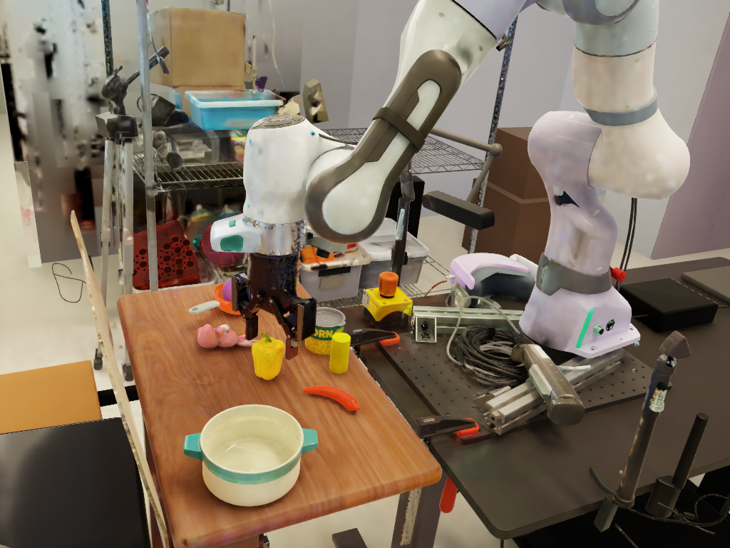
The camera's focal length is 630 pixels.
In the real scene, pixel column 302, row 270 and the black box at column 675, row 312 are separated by 1.39 m, point to point.
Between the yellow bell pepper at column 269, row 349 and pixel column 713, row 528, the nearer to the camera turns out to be the yellow bell pepper at column 269, row 349.
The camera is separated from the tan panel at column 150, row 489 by 0.68 m.
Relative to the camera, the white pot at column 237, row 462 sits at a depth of 0.81 m.
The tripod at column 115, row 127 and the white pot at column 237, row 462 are 1.34 m apart.
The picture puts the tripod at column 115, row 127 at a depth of 1.83 m.
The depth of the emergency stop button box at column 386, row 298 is 1.24 m.
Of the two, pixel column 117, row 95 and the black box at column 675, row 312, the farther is pixel column 117, row 95.
